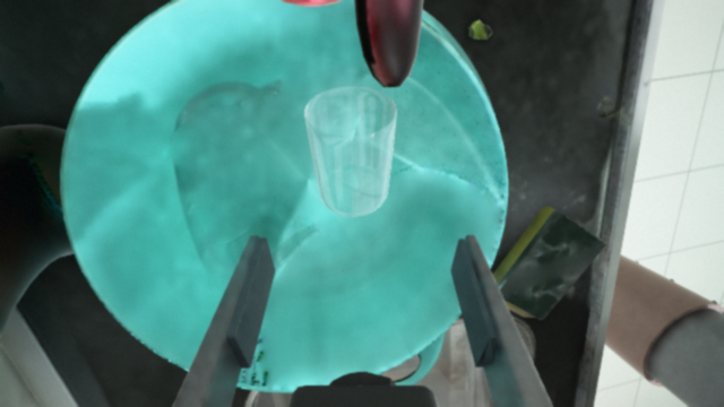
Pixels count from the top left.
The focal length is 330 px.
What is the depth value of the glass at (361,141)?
18.0 cm

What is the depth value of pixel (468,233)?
21.2 cm

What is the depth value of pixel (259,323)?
12.3 cm

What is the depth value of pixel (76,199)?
14.8 cm

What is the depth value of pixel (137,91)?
15.3 cm

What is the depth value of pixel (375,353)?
21.9 cm

